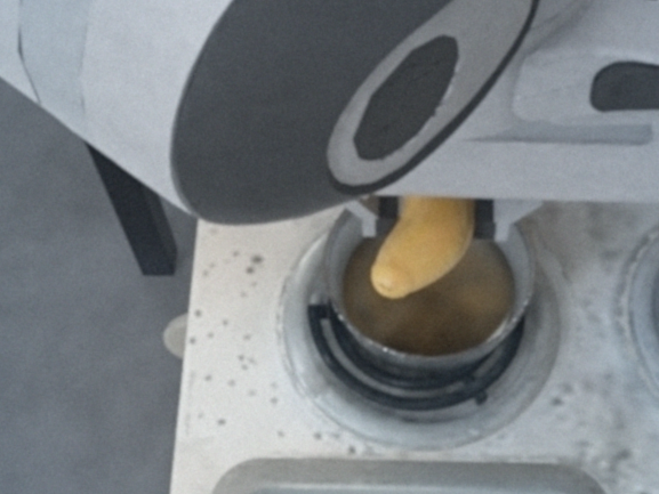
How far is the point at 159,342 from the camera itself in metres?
1.341

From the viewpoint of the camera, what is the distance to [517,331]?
52.6 cm

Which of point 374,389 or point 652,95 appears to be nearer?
point 652,95

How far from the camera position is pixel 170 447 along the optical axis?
1280 millimetres

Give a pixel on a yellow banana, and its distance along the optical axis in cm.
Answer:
(401,259), 44.2 cm

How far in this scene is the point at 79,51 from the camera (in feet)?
0.758

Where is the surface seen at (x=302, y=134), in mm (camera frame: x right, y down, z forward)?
(-5, -22, 228)

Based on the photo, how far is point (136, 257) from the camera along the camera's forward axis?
1340mm

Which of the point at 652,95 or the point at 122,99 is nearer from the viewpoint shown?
the point at 122,99

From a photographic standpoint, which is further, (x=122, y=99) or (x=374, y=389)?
(x=374, y=389)

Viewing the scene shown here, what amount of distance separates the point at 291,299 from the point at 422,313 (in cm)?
6.5

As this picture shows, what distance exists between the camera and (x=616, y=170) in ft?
1.345

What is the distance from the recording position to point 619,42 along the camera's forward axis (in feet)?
1.096

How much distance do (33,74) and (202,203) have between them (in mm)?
46

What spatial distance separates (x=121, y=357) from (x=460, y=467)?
2.879 ft

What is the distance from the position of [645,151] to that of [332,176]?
19.0 centimetres

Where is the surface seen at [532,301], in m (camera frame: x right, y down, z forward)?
(0.096, 0.026, 0.545)

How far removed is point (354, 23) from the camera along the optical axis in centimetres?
21.8
